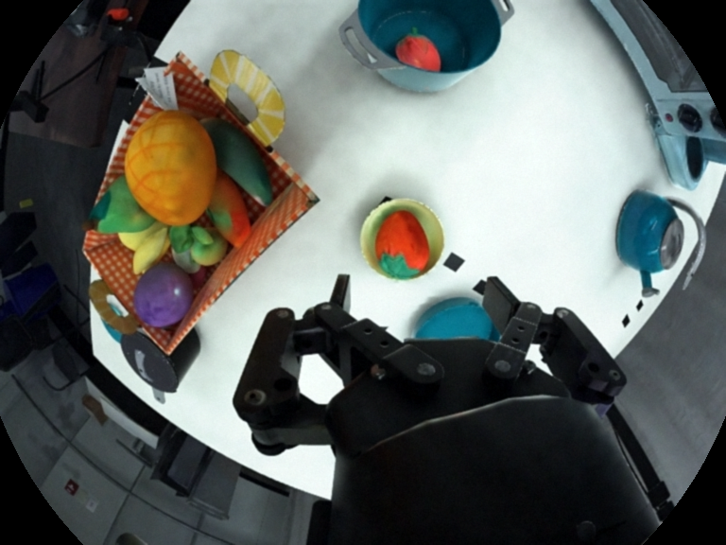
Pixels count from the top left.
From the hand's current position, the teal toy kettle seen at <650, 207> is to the right.
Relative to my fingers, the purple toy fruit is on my left.
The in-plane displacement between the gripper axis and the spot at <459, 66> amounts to 0.057 m to the right and 0.184 m up.
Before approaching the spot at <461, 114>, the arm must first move 0.059 m to the right and 0.131 m up.
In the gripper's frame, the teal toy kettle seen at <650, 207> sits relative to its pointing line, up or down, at 0.073 m up.
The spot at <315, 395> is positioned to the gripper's left.
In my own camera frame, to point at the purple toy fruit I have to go down.
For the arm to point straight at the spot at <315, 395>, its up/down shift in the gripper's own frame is 0.260 m down.
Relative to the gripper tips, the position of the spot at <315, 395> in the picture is lower.
